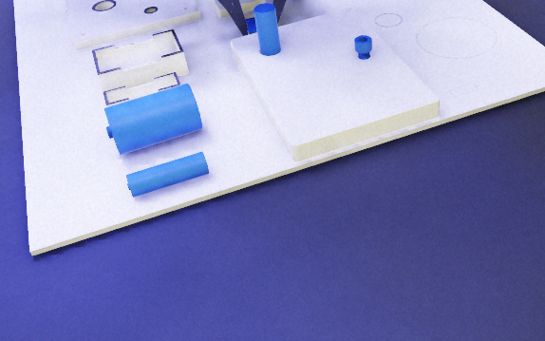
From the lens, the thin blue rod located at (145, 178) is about 0.42 meters away.
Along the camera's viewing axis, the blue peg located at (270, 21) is 0.49 meters out.
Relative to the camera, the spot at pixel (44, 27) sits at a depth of 0.62 meters.
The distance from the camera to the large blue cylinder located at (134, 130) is 0.44 meters.
